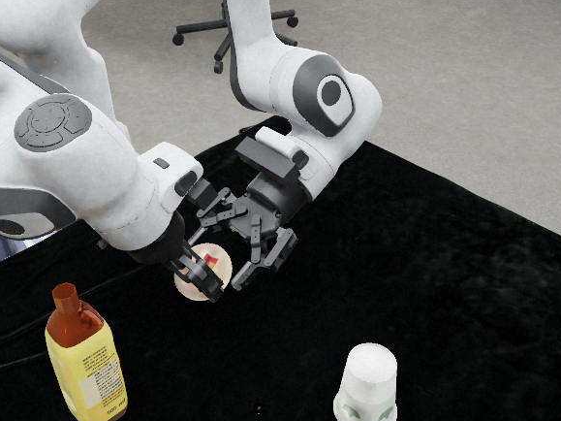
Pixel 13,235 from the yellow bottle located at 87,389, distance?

18.4 cm

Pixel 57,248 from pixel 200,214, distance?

25.0 cm

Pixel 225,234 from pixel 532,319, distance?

45.5 cm

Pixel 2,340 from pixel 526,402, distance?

66.9 cm

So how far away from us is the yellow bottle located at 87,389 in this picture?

69.3 cm

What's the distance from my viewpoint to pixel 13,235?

64.9 cm

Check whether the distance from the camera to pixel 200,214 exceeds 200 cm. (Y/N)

N

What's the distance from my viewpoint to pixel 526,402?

79.0 cm

